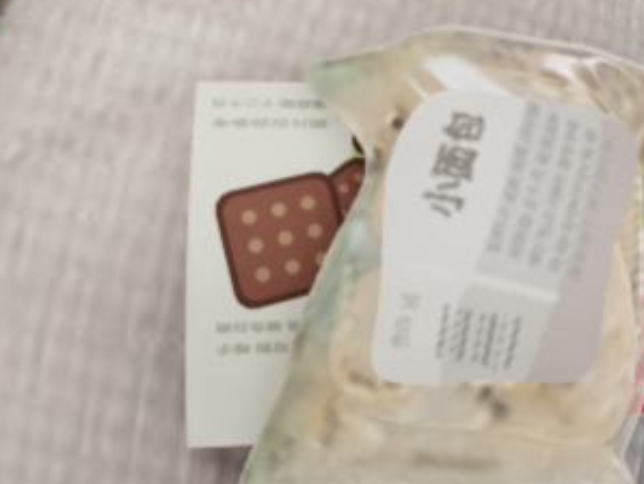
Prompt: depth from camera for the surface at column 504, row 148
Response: Approx. 16.2 cm.

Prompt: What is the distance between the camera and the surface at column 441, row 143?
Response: Approx. 16.4 cm.

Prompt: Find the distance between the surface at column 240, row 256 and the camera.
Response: Approx. 19.1 cm.

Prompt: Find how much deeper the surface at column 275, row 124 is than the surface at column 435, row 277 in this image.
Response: Approx. 4.0 cm.

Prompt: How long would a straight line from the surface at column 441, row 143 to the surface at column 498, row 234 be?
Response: Approx. 2.5 cm.

